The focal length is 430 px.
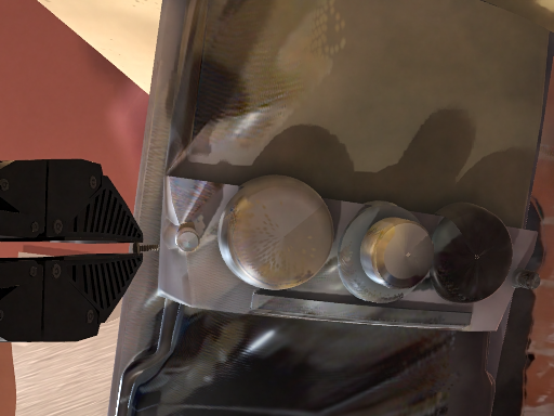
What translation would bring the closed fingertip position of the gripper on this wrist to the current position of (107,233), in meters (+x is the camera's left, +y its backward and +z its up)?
(-0.010, 0.034, 0.009)

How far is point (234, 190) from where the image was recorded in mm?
224

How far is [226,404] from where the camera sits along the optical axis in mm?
243

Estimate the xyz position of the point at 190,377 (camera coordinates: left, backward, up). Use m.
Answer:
(0.048, -0.239, -0.095)

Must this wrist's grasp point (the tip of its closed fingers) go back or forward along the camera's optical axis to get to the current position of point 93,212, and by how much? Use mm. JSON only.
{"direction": "back", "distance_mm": 42}

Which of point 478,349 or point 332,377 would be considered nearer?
point 332,377

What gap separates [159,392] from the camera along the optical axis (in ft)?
0.788

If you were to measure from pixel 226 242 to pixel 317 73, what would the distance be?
0.103m

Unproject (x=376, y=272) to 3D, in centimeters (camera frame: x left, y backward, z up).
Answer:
(-5.1, -21.8, -3.3)

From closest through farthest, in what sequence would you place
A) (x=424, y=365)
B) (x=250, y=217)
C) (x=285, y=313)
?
(x=250, y=217), (x=285, y=313), (x=424, y=365)

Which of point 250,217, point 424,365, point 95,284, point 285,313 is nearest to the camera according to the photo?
point 95,284

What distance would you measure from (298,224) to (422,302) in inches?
3.72

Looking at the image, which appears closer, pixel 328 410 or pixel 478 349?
pixel 328 410

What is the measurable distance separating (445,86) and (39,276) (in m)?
0.229

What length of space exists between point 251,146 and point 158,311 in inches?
4.30

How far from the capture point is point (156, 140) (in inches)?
9.47

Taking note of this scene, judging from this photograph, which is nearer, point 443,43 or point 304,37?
point 304,37

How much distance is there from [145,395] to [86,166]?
0.149m

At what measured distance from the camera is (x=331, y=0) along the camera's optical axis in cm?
23.4

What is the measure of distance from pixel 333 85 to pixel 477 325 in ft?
0.577

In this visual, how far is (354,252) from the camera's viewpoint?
0.230 meters

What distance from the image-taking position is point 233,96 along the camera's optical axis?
22.7cm

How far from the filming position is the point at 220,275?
9.00 inches

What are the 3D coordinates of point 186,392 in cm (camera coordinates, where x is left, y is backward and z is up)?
(5.1, -24.0, -10.4)

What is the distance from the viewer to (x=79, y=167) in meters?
0.150

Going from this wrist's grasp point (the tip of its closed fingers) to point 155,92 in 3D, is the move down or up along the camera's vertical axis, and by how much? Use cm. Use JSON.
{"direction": "up", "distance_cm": 8.4}

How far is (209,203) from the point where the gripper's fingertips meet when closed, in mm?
52
